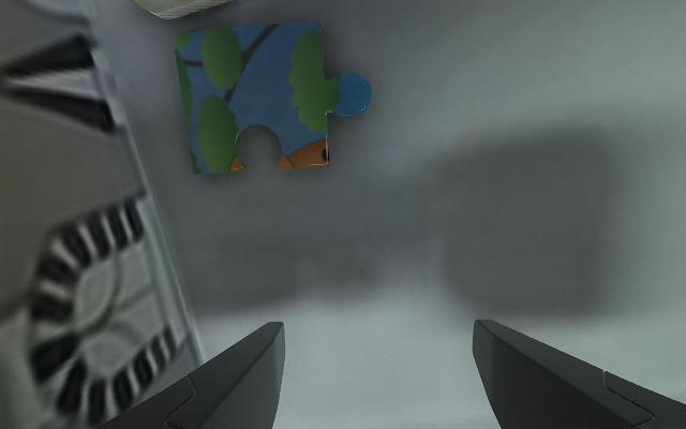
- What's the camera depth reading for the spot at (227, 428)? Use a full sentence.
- The z-distance from the camera to the spot at (227, 428) is 6.5 cm.
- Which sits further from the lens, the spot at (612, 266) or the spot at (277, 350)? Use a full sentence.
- When the spot at (277, 350) and the spot at (612, 266) are compared by camera distance, the farther is the spot at (612, 266).
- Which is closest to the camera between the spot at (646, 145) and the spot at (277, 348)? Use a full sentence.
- Comparing how far the spot at (646, 145) and the spot at (277, 348) are from the camera, the nearer is the spot at (277, 348).
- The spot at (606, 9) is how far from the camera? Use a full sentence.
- The spot at (606, 9) lies at roughly 10.8 cm from the camera.
